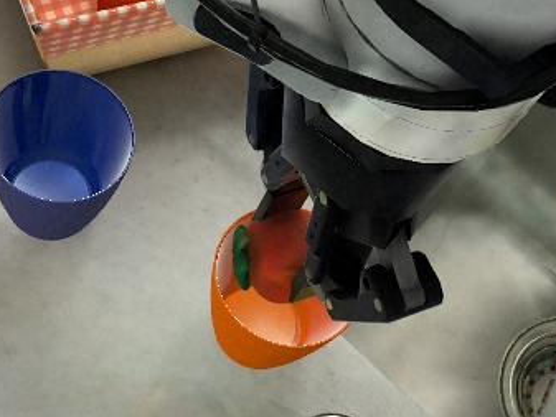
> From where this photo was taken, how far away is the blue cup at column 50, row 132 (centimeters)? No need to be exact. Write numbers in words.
sixty-nine centimetres
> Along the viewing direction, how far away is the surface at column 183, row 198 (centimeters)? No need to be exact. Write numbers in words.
seventy-two centimetres
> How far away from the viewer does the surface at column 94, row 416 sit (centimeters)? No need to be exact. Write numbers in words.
sixty-six centimetres
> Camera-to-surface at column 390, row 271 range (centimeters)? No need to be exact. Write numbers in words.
fifty centimetres
